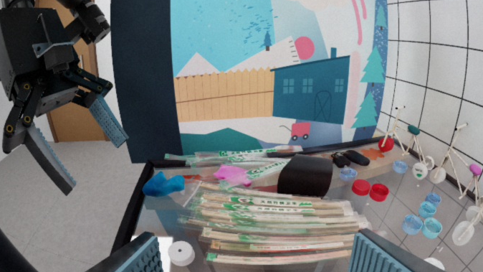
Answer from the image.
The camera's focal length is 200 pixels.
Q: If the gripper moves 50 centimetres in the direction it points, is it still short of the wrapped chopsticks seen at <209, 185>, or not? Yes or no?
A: No
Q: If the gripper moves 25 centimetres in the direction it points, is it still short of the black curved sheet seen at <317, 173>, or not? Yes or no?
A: No
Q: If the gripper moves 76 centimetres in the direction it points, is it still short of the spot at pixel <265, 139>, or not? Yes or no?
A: No
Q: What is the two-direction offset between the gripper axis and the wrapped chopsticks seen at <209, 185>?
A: To line the gripper up with the wrapped chopsticks seen at <209, 185> in its own frame, it should move 2.6 inches to the left and 0.7 inches down.
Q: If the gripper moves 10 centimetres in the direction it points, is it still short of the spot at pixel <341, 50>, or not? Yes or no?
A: Yes
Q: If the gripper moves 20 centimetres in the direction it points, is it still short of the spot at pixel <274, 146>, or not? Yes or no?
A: Yes
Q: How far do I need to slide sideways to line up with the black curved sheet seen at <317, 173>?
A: Laterally, the black curved sheet seen at <317, 173> lies away from the gripper tips by 3.9 inches to the right.
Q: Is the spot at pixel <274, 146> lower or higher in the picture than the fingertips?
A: In the picture, the spot at pixel <274, 146> appears higher than the fingertips.
